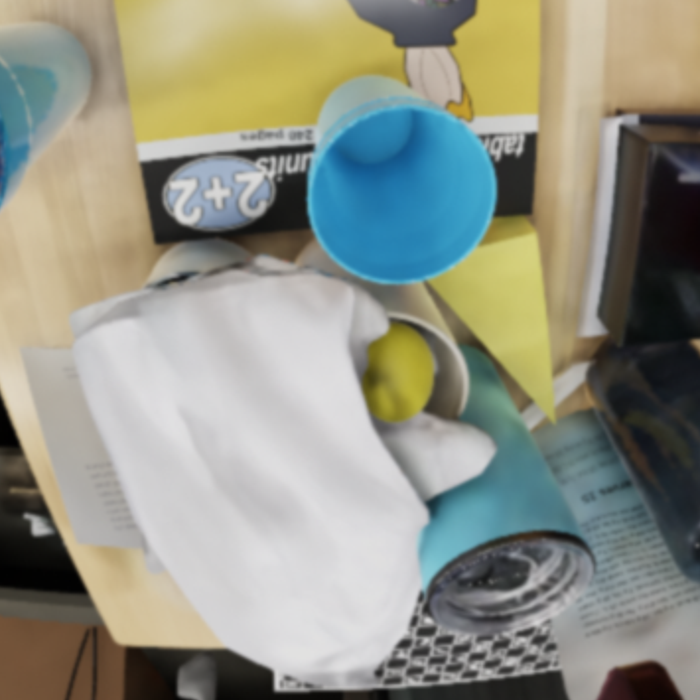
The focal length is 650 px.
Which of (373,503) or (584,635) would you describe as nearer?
(373,503)

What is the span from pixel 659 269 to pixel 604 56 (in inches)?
5.07

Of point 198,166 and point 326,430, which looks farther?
point 198,166

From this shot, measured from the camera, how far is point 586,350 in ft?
1.49

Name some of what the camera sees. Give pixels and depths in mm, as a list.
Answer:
- white crumpled cloth [245, 472]: 343 mm

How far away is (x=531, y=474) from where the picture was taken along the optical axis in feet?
1.08

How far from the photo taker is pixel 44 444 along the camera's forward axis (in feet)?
1.54

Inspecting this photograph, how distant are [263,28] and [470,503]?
0.26 m

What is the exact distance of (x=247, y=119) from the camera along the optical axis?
33.4 centimetres

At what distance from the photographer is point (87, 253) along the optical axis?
38.2 centimetres

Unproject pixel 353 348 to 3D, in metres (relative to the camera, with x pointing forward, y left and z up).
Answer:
(0.286, -0.002, 0.001)

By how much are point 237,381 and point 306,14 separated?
190 mm

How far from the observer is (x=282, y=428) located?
0.31 metres

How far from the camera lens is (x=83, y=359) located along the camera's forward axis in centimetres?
33.1

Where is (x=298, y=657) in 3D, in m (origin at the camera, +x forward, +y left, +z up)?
(0.464, 0.036, -0.237)

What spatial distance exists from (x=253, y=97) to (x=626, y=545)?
354 millimetres

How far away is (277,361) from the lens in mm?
290

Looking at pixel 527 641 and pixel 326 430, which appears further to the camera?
pixel 527 641
